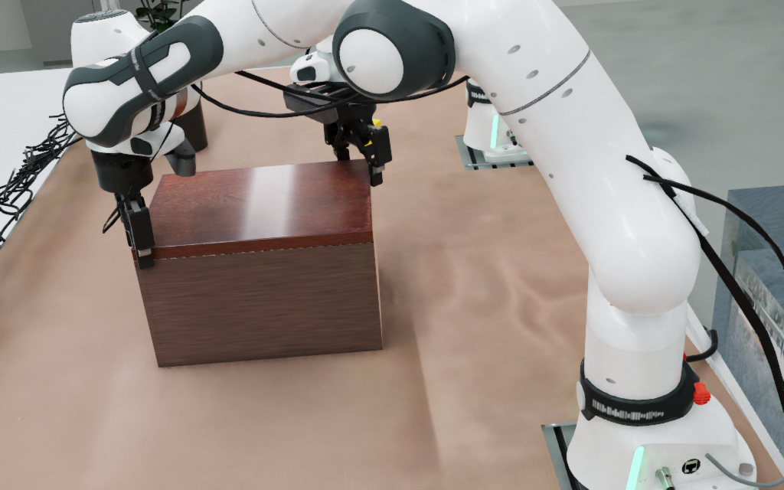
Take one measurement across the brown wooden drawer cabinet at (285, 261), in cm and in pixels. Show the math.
Actual size ≈ 34.8 cm
Endpoints: (136, 273), (376, 254)
Apparent size = √((376 - 136)² + (273 - 254)²) = 241 px
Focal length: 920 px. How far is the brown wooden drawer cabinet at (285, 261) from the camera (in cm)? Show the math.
Distance from the camera = focal length × actual size / apparent size = 920 × 34.8 / 241 = 132.8 cm
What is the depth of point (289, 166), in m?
1.529
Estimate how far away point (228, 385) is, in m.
1.362
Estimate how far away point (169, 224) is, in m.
1.370
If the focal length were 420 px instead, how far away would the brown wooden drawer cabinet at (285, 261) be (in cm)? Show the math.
Distance from the camera = focal length × actual size / apparent size = 420 × 34.8 / 241 = 60.6 cm
